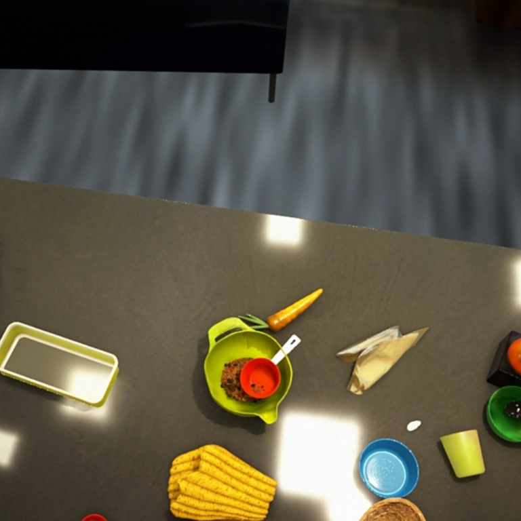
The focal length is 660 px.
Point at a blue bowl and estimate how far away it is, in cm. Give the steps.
Pixel: (378, 469)
Endpoints: (359, 468), (418, 468)
Size in pixels = 418 - 359 = 59 px
Physical size ≈ 11.8 cm
Distance from the camera = focal length * physical size / size in pixels = 660 * 11.8 / 59 = 132.0 cm
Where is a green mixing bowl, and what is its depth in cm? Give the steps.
Pixel: (249, 337)
Endpoints: (207, 354), (289, 387)
Size in pixels = sqrt((289 - 207)^2 + (387 - 354)^2) = 88 px
Physical size ≈ 18.9 cm
Distance from the camera = focal length * physical size / size in pixels = 660 * 18.9 / 88 = 141.7 cm
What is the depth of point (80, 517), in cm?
135.4
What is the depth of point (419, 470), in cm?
138.6
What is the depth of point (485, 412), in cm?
144.3
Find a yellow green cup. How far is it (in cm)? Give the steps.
Pixel: (467, 444)
Endpoints: (448, 457), (480, 450)
Size in pixels = sqrt((480 - 448)^2 + (457 - 450)^2) = 33 px
Physical size ≈ 6.5 cm
Distance from the camera = focal length * physical size / size in pixels = 660 * 6.5 / 33 = 130.0 cm
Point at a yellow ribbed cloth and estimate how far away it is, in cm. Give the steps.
Pixel: (197, 476)
Endpoints: (168, 481), (277, 484)
Size in pixels = sqrt((277 - 168)^2 + (484 - 481)^2) = 109 px
Physical size ≈ 22.6 cm
Distance from the camera = focal length * physical size / size in pixels = 660 * 22.6 / 109 = 136.8 cm
